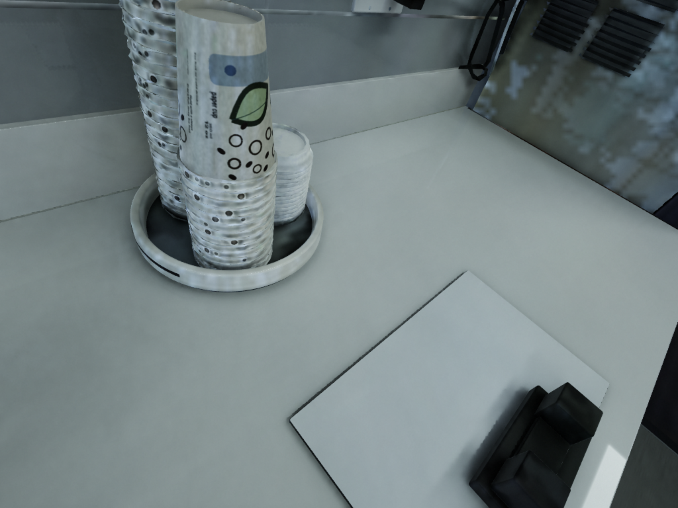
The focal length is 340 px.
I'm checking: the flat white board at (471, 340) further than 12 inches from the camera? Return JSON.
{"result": true}
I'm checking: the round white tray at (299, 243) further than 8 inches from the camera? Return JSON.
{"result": true}
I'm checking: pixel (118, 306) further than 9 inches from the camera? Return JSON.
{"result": true}
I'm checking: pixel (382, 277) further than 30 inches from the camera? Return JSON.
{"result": false}
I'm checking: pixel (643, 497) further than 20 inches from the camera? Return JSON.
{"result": true}
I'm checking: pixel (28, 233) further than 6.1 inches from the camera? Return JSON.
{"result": true}
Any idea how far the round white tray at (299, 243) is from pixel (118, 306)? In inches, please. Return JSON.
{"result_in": 8.0}
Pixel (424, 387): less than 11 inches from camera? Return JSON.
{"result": false}
